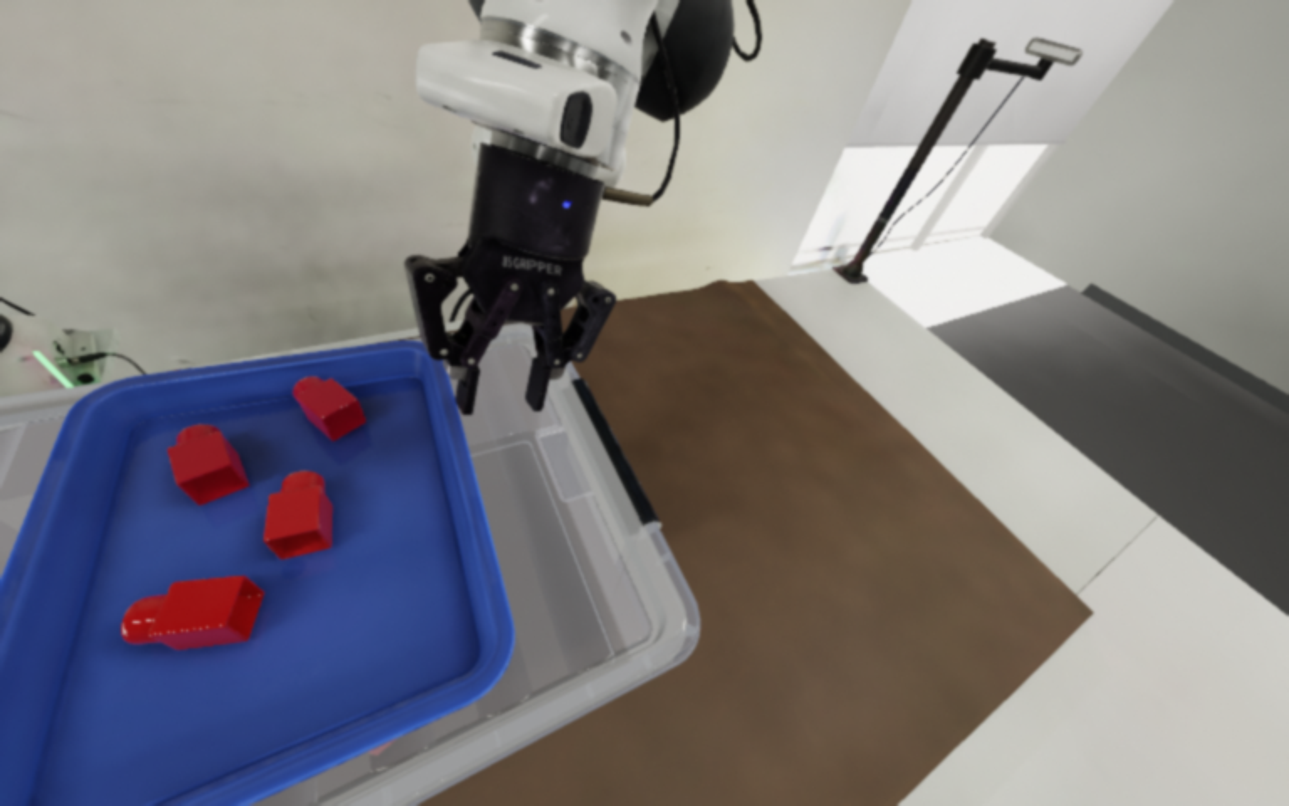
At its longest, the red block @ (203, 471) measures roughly 2.4 in.
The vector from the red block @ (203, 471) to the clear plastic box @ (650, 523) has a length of 13.2 in.
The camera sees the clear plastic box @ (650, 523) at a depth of 15.7 in.
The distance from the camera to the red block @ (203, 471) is 12.9 in.
